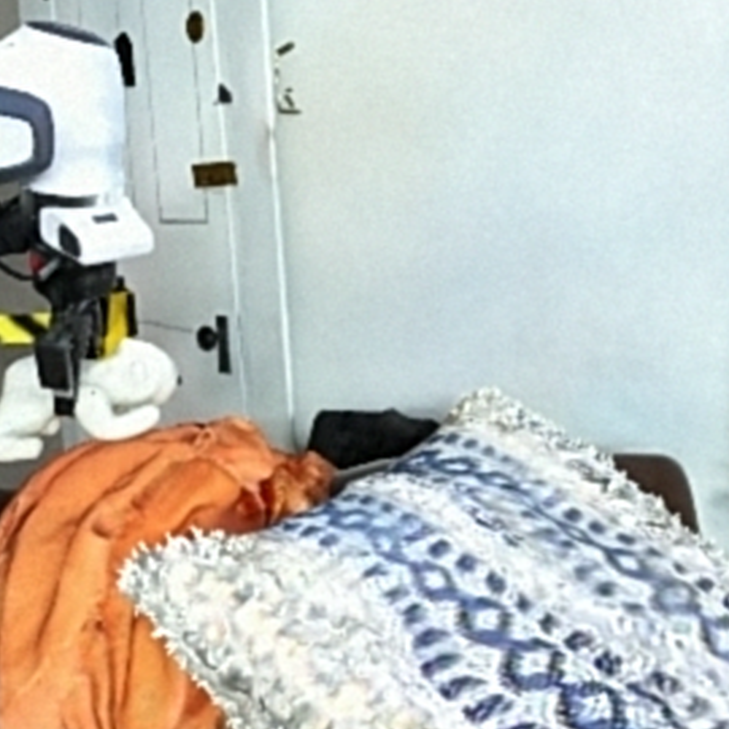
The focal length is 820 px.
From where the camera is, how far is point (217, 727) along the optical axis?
722 mm

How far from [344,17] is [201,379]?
899mm

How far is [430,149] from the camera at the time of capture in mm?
1269

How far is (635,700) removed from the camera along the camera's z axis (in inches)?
23.19

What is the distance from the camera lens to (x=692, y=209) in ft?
3.25

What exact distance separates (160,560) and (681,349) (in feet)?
2.35

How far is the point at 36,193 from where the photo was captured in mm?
675

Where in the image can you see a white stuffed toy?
(101,409)

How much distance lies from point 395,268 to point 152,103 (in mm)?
835

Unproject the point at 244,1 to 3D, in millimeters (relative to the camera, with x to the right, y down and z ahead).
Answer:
(-231, -701, 1511)

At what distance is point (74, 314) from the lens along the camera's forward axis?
73.8 cm

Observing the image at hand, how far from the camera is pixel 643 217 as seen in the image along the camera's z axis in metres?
1.04

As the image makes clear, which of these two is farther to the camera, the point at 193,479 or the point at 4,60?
the point at 193,479

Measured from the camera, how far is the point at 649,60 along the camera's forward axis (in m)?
0.99

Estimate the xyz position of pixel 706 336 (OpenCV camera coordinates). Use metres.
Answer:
(0.417, -0.041, 1.016)

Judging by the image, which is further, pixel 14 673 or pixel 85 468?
pixel 85 468

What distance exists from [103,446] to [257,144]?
83.3 cm
